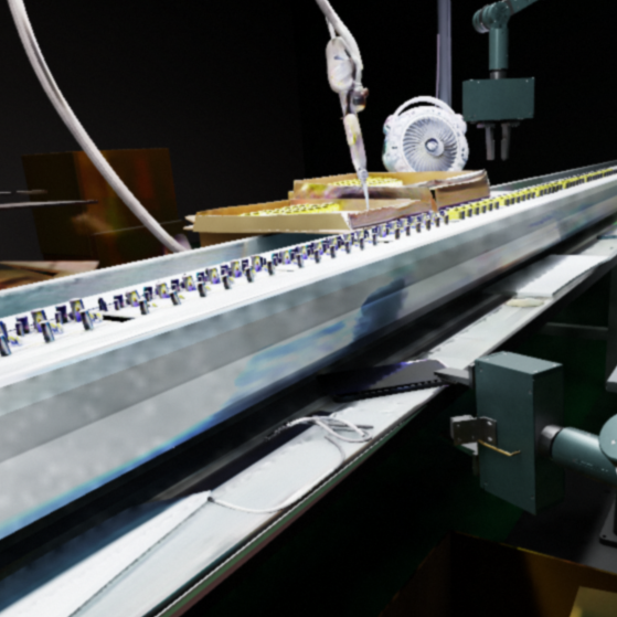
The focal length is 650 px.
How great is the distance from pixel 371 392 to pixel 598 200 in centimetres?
131.0

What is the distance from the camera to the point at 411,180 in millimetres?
1559

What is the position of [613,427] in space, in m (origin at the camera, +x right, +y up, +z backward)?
(0.241, -0.094, -0.487)

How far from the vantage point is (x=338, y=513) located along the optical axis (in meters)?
1.688

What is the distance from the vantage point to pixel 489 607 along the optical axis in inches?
33.89

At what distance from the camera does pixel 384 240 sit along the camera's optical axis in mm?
953

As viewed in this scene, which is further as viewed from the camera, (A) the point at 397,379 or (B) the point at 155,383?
(A) the point at 397,379

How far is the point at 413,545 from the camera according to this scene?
1512 millimetres

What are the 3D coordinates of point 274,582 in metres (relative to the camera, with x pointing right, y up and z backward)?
(-0.074, -0.617, -1.437)

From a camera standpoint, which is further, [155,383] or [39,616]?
[155,383]

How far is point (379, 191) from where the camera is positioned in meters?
1.312

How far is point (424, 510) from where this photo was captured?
1.659 m

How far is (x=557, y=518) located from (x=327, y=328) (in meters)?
0.691

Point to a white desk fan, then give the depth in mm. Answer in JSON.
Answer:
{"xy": [436, 134], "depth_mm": 1992}

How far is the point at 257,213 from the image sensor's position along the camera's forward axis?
1.233 m

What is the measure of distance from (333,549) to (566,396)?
1.215m

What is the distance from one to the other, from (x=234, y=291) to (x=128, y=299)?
0.098 m

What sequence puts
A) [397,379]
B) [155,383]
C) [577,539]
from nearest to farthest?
1. [155,383]
2. [397,379]
3. [577,539]
